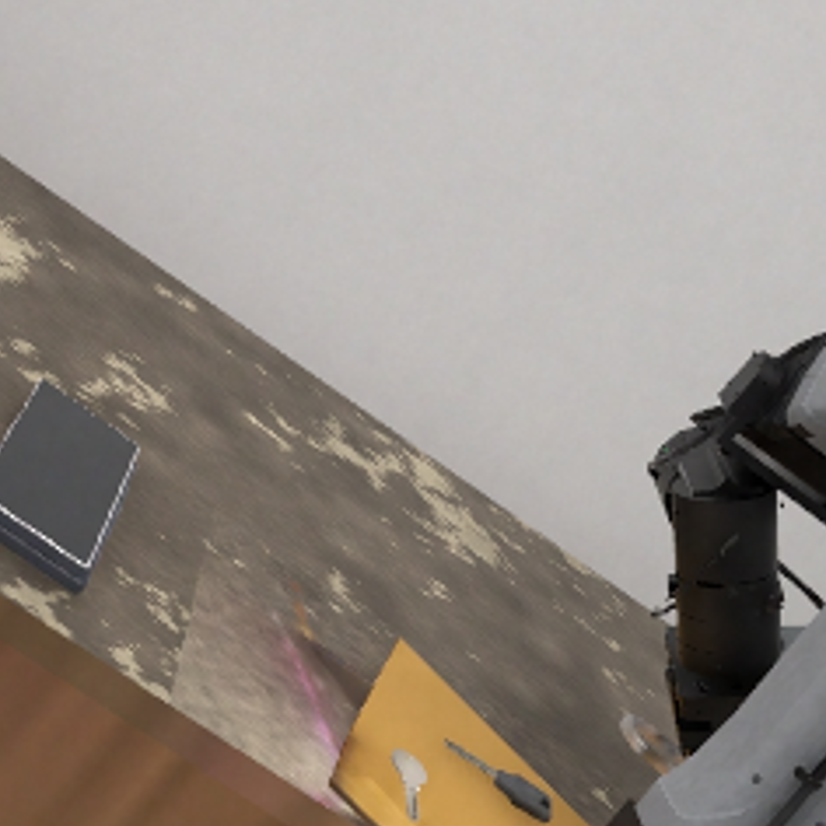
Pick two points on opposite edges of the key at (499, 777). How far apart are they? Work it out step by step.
Physical span ≈ 7.7 cm
Opposite edges: (445, 738), (552, 815)
Span in pixels = √((552 − 445)² + (815 − 738)²) = 132 px
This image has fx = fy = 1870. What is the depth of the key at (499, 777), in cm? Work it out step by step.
Distance = focal length × physical span ÷ span in pixels = 1870 × 7.7 ÷ 132 = 109.1 cm
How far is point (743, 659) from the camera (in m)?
1.032
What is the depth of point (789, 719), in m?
0.769
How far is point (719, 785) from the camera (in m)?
0.776
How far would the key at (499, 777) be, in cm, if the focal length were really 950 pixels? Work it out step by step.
Distance = focal length × physical span ÷ span in pixels = 950 × 7.7 ÷ 132 = 55.4 cm
